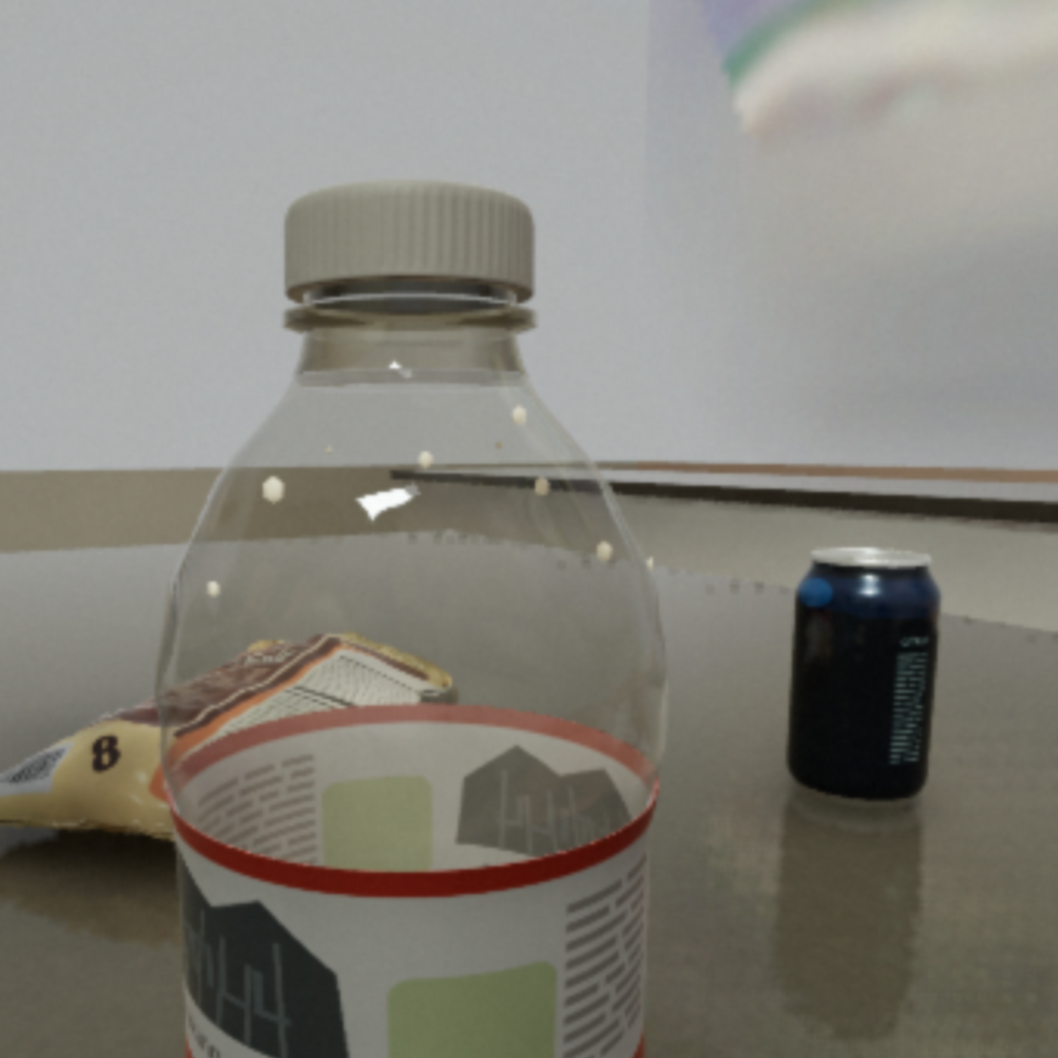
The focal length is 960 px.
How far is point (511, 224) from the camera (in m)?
0.105
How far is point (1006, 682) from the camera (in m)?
0.716
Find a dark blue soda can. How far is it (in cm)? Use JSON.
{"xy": [883, 660], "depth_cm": 44.5}
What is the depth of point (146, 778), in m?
0.408
